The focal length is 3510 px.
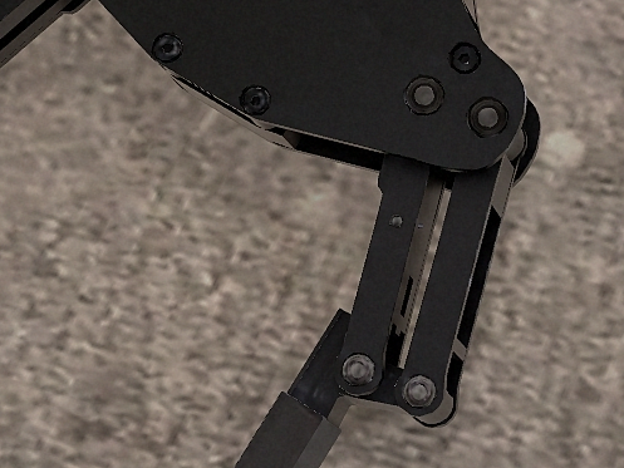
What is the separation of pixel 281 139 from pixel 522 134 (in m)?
0.038

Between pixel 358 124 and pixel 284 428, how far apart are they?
4.7 centimetres

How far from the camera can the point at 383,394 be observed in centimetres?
52.9

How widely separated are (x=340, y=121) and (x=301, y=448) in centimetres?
5.0

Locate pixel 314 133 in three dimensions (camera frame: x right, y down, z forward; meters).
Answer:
(0.000, -0.015, 0.531)

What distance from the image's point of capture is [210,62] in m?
0.535

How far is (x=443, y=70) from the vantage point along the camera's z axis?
529 millimetres

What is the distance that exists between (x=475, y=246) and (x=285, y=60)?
1.60 inches

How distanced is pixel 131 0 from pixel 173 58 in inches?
0.45

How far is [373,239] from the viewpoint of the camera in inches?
20.88

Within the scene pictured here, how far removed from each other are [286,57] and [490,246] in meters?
0.044

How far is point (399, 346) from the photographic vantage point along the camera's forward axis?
21.37 inches

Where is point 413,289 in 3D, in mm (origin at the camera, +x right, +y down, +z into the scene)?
(16, 9, 542)

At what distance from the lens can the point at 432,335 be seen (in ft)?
1.728

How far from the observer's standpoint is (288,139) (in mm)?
547

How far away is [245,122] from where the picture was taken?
54.8 cm

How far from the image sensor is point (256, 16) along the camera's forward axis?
535 millimetres

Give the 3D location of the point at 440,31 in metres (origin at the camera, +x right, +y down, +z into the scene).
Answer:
(0.019, -0.031, 0.530)
